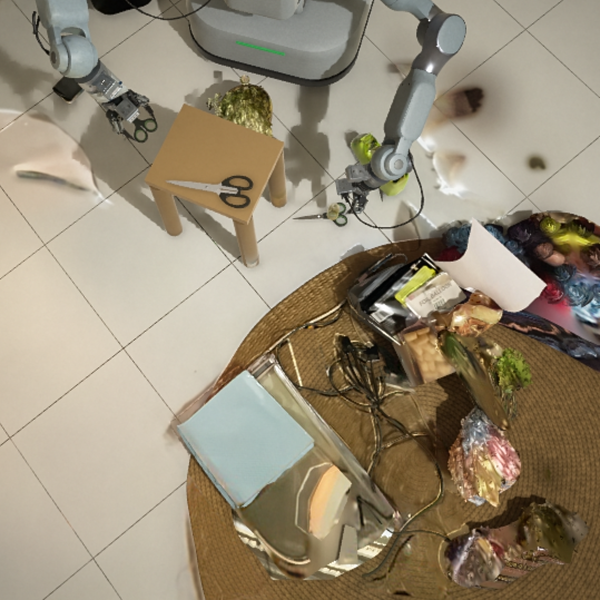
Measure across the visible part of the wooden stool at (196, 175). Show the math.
True size ≈ 29.9 cm
Opposite edges: (154, 158), (258, 201)
Apparent size = √((258 − 154)² + (201 − 158)²) = 113 px
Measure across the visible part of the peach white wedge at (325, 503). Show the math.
True size ≈ 18.0 cm
Opposite edges: (311, 533), (341, 473)
Apparent size = √((341 − 311)² + (533 − 473)²) = 67 px
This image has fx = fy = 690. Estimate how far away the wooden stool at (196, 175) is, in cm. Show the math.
Depth = focal length × true size ÷ apparent size = 690 × 29.9 ÷ 113 = 182.6 cm
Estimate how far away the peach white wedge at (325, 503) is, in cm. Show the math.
Depth = focal length × true size ÷ apparent size = 690 × 18.0 ÷ 67 = 185.4 cm
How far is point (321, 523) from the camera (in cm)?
187.7
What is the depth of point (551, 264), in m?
1.998
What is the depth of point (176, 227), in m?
2.145
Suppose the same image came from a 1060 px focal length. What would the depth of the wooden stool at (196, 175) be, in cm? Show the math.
Depth = focal length × true size ÷ apparent size = 1060 × 29.9 ÷ 113 = 280.5 cm
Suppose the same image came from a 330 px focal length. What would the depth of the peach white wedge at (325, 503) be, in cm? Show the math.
Depth = focal length × true size ÷ apparent size = 330 × 18.0 ÷ 67 = 88.7 cm
